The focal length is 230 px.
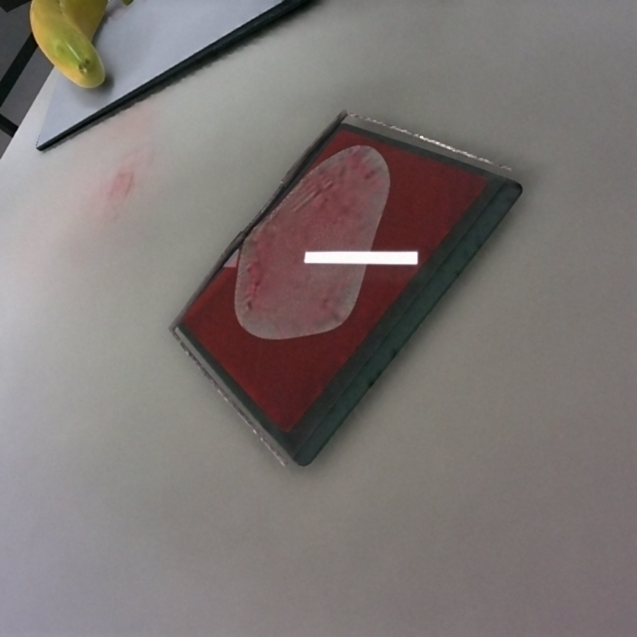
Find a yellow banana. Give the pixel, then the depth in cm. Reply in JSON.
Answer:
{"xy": [67, 36], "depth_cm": 17.2}

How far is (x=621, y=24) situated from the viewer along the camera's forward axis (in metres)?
0.10

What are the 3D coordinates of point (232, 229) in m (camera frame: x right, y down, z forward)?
(-0.046, -0.047, 0.121)

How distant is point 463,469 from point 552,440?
2.6 centimetres

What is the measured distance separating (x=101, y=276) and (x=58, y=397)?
0.232 ft

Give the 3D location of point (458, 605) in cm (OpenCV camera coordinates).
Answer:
(3.8, 7.8, 6.2)

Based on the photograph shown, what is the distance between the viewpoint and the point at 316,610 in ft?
0.23

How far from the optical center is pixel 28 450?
11.6 cm

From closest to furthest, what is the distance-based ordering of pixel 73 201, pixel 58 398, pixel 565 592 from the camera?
pixel 565 592, pixel 58 398, pixel 73 201

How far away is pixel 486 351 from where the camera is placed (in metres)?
0.08

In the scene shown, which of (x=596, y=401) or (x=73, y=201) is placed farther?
(x=73, y=201)

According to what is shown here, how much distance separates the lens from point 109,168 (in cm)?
17.0

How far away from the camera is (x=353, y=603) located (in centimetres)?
6.7

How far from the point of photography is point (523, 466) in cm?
6.6

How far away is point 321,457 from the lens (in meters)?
0.08

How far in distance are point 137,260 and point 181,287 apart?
42 mm

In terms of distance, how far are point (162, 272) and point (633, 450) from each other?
0.19 meters

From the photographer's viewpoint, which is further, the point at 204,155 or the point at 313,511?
the point at 204,155
